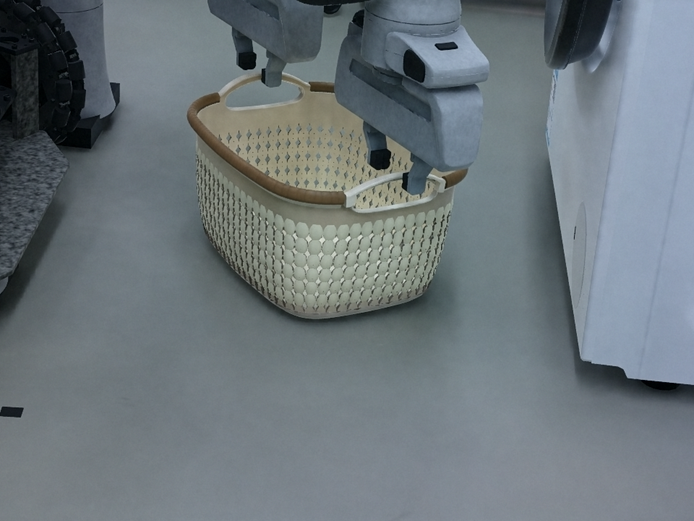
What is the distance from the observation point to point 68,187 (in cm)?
168.5

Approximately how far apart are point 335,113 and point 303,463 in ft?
1.751

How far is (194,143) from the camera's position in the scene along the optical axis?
72.38 inches

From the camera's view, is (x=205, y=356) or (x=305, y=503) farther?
(x=205, y=356)

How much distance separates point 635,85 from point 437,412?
0.346 m

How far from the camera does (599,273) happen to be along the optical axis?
4.296 feet

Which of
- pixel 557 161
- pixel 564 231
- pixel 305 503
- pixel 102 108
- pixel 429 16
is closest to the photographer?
pixel 305 503

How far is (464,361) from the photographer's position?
1403 mm

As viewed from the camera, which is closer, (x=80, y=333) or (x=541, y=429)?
(x=541, y=429)

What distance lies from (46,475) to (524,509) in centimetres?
39.7

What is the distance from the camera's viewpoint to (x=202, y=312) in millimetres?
1445

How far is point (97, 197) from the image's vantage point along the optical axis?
166.7 cm

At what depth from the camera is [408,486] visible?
1208 millimetres

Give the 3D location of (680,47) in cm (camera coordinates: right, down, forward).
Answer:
(28.3, -18.0, 121.0)

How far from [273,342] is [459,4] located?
37.5cm

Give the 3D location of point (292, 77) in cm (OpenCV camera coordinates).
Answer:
(-6.1, -20.5, 161.0)

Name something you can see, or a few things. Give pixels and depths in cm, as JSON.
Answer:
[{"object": "cream basket", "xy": [298, 241], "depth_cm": 138.6}]

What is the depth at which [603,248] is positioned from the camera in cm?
129.8
